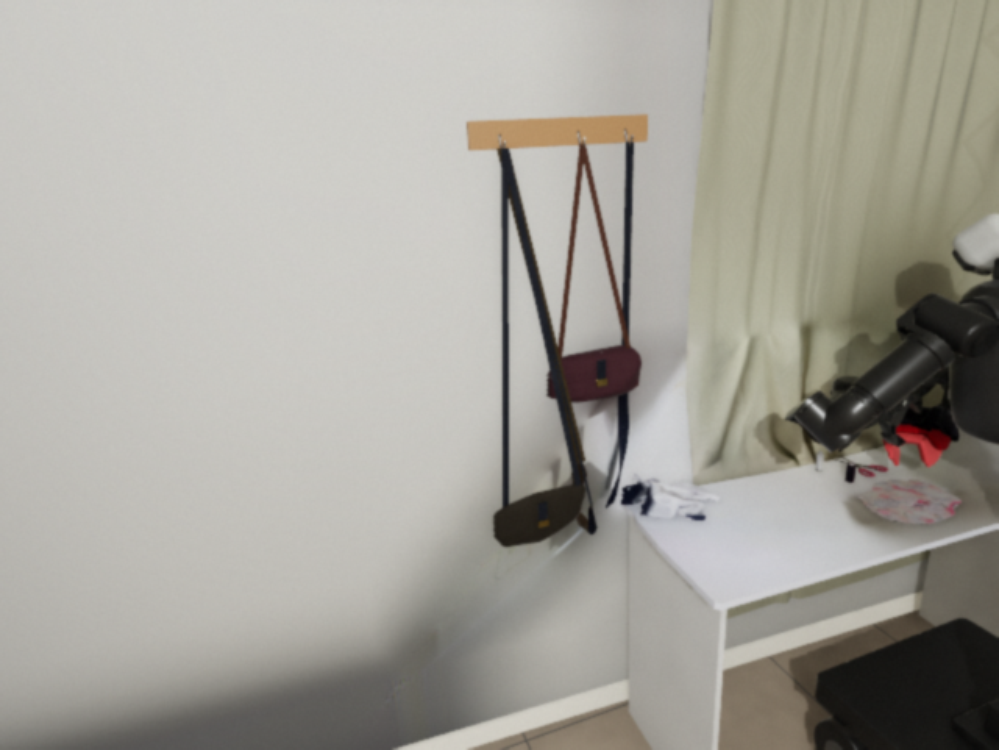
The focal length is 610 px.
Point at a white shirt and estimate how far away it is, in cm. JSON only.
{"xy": [678, 496], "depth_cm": 166.4}
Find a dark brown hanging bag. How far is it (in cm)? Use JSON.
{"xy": [536, 510], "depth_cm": 156.0}
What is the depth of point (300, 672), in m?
1.611
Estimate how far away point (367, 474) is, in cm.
150.8
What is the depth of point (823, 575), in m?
1.371
